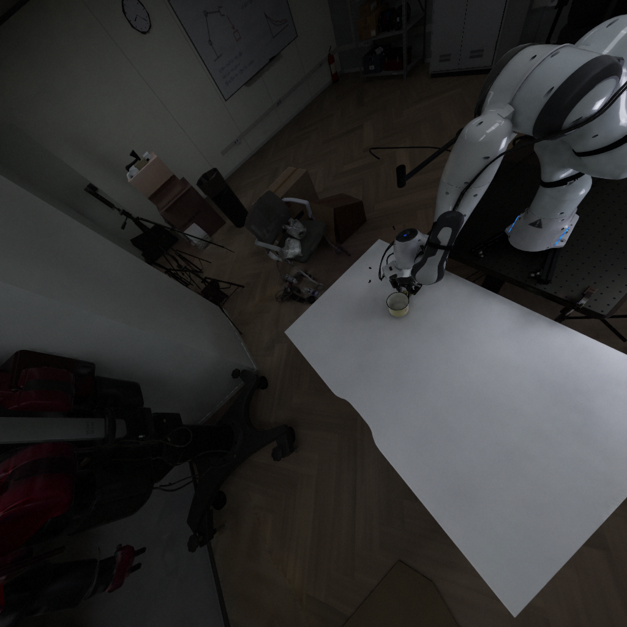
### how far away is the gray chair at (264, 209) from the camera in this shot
75.4 inches

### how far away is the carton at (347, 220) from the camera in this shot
85.1 inches

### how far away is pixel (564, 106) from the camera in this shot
13.5 inches

